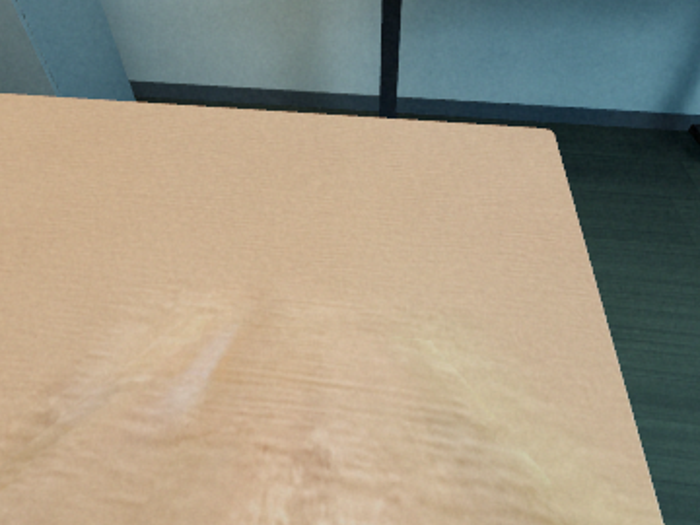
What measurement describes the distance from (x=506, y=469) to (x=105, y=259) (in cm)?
33.8

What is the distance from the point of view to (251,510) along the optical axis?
0.249 metres

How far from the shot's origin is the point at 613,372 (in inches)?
11.93

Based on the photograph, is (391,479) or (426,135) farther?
(426,135)

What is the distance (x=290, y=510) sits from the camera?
0.813ft

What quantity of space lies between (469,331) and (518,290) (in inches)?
2.30

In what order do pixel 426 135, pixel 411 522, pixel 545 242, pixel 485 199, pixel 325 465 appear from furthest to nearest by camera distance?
pixel 426 135 → pixel 485 199 → pixel 545 242 → pixel 325 465 → pixel 411 522

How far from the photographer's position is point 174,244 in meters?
0.408

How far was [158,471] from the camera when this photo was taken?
0.266 m

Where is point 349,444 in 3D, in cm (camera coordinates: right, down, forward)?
(0.1, 10.7, 27.3)

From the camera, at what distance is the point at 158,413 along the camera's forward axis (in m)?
0.292

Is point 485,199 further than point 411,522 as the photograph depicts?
Yes

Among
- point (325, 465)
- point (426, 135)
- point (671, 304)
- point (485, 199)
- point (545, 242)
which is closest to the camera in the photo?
point (325, 465)

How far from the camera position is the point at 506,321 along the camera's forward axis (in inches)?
13.24

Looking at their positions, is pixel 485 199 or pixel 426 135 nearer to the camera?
pixel 485 199

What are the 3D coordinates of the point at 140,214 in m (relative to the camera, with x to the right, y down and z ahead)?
(-0.186, -0.041, 0.438)

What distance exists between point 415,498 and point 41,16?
6.171 feet

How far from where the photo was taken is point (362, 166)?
1.604ft

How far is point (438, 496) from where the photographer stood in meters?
0.250

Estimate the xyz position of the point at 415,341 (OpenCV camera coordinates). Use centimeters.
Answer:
(4.7, 5.6, 32.6)

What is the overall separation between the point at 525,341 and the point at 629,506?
113 millimetres

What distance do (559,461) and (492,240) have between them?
192mm

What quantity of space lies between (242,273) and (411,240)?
0.142m
